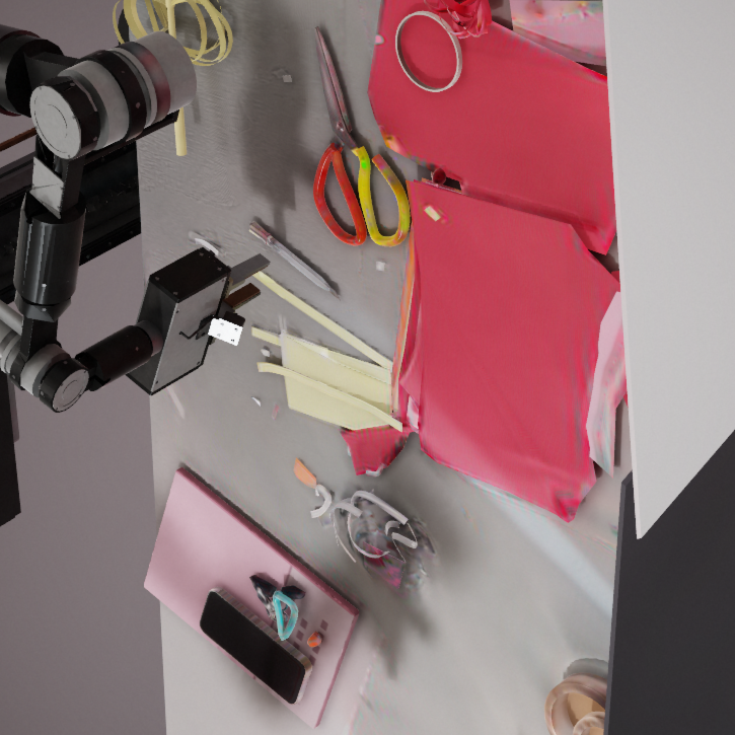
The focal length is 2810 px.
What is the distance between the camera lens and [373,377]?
3.08 metres

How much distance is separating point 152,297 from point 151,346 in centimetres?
5.1

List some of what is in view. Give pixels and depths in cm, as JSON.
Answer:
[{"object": "yellow paper flower", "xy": [161, 2], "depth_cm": 302.1}, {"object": "yellow paper sheet", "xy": [374, 392], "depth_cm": 308.8}, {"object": "red sheet", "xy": [508, 419], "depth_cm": 295.1}, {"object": "scissors", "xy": [338, 114], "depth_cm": 294.2}]

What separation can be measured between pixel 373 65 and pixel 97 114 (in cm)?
37.6

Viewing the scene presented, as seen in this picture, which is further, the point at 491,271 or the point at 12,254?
the point at 12,254

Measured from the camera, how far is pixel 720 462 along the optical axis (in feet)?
7.48

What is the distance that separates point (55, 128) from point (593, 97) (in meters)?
0.52

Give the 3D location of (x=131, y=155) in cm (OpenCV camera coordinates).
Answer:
(-30.7, -27.5, 365.3)

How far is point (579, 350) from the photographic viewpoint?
2854 millimetres

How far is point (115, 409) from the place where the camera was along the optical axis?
15.194ft

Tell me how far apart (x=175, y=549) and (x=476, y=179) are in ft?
2.55

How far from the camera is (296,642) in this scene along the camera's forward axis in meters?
3.34

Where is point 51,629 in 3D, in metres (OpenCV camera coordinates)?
(-0.563, 0.466, 5.003)

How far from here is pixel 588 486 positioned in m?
2.93

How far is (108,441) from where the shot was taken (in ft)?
15.34

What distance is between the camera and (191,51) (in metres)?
3.03

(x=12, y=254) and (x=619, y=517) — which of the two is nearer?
(x=619, y=517)
